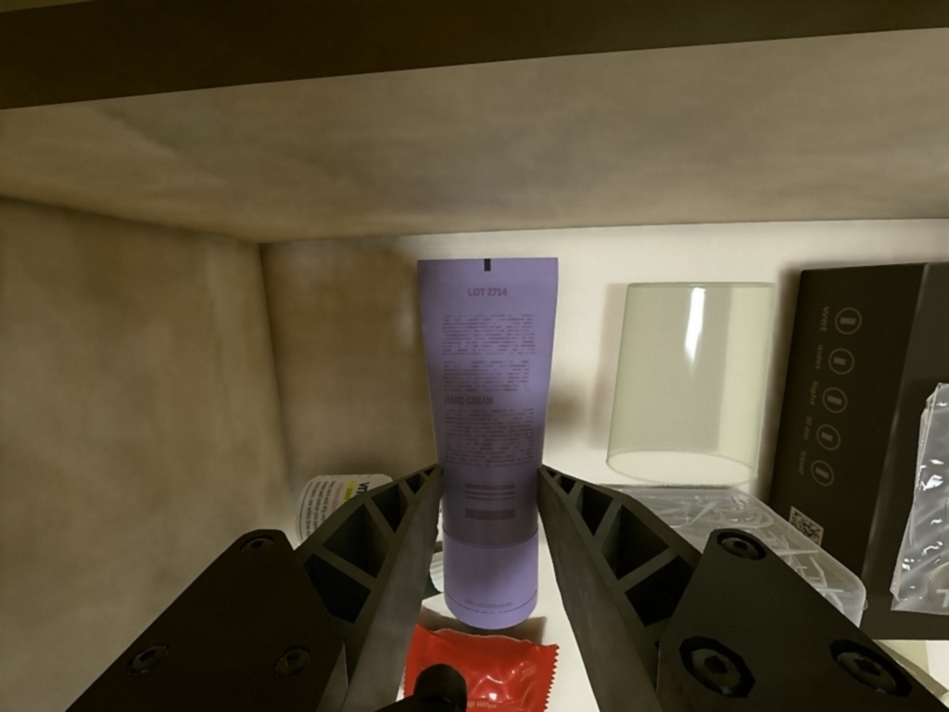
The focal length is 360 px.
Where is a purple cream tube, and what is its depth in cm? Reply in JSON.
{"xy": [491, 356], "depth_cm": 10.6}
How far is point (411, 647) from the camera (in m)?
0.165
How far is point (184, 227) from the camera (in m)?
0.106
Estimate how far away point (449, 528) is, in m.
0.104
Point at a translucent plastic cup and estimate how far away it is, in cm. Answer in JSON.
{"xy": [706, 343], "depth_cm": 11.7}
